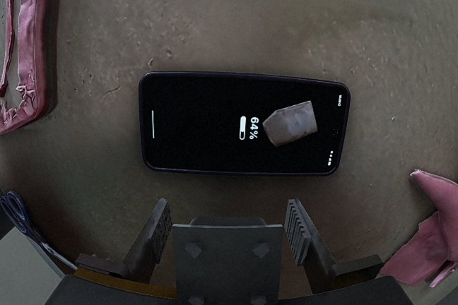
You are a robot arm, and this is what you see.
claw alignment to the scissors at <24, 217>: 30.0 cm to the left, 8.0 cm down
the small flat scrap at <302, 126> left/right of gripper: right
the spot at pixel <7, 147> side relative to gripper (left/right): left
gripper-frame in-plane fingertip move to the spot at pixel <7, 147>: 29.7 cm to the left, 2.4 cm up
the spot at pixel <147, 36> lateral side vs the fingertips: left
